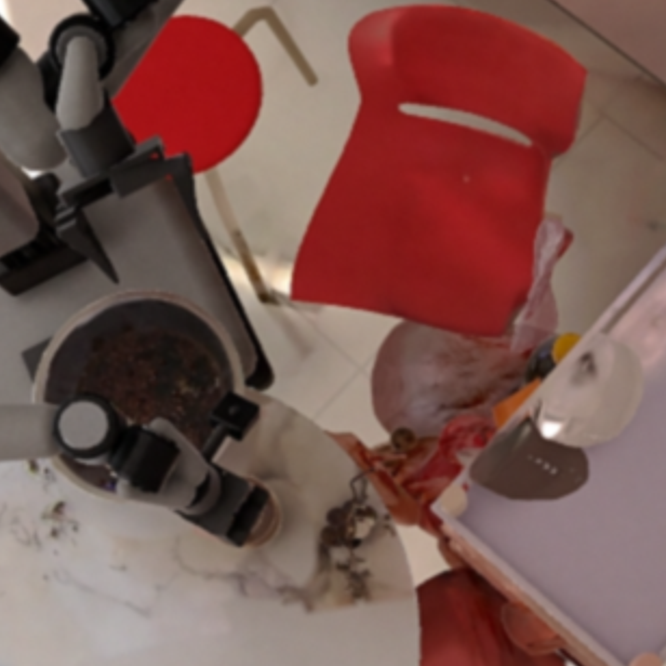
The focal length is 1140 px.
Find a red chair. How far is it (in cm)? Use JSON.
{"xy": [416, 225], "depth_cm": 170.7}
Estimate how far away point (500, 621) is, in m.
1.52
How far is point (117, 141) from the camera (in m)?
1.01
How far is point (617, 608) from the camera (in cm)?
114.0
